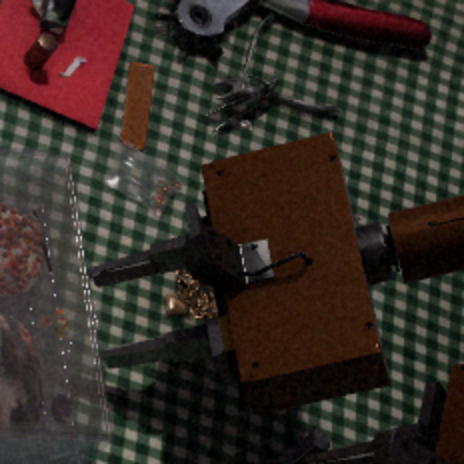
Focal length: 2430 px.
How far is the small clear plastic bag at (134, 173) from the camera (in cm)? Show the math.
Physical size ≈ 4.6 cm
Edges: (112, 160), (170, 195)
Apparent size = sqrt((170 - 112)^2 + (195 - 160)^2) = 68 px
Distance = focal length * physical size / apparent size = 2430 * 4.6 / 68 = 164.4 cm
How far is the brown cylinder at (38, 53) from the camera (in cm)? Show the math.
Physical size ≈ 2.8 cm
Edges: (28, 67), (52, 36)
Apparent size = sqrt((52 - 28)^2 + (67 - 36)^2) = 39 px
Distance = focal length * physical size / apparent size = 2430 * 2.8 / 39 = 174.5 cm
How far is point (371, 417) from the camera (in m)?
1.599
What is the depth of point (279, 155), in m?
1.476
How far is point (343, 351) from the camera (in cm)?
140.3
